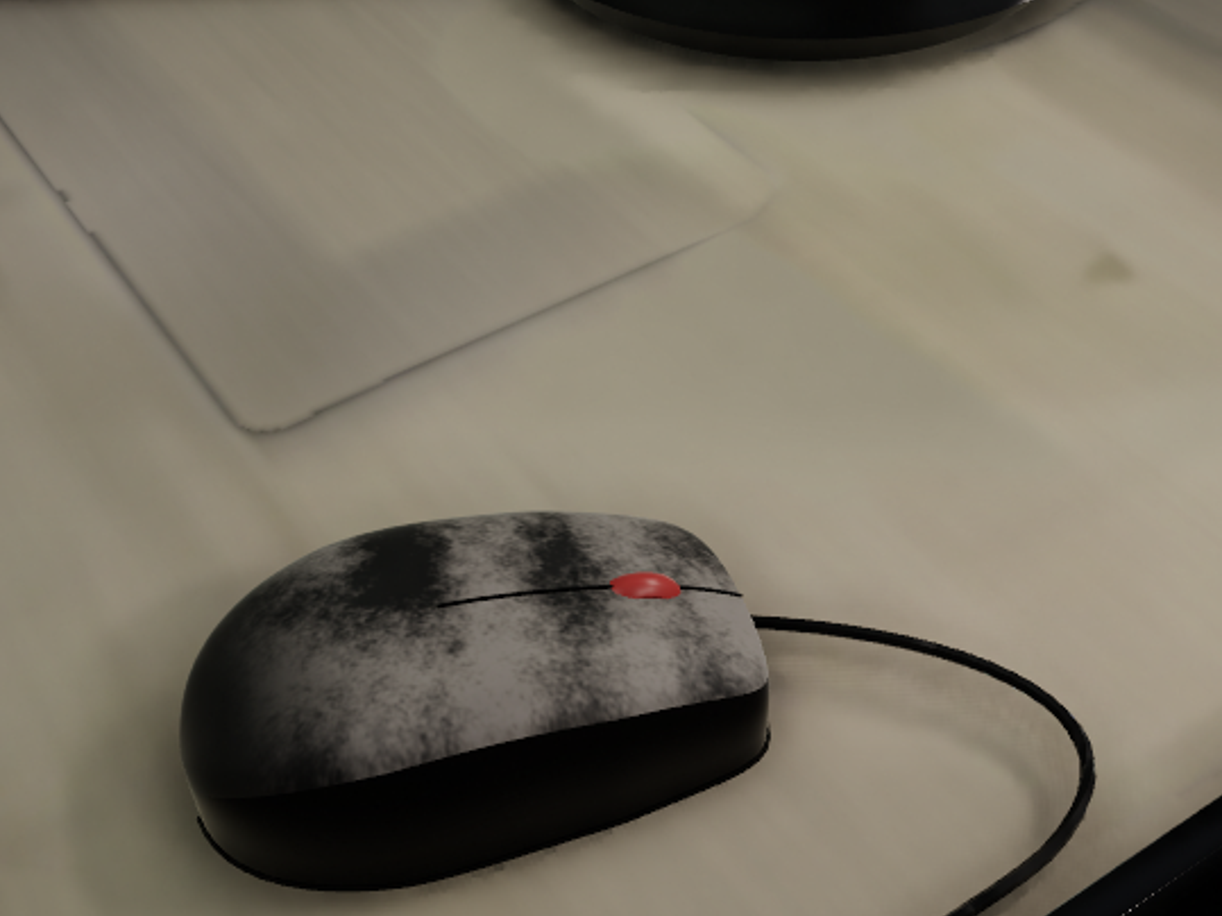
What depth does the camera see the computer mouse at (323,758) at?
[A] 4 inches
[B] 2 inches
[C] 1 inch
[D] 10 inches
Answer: [D] 10 inches
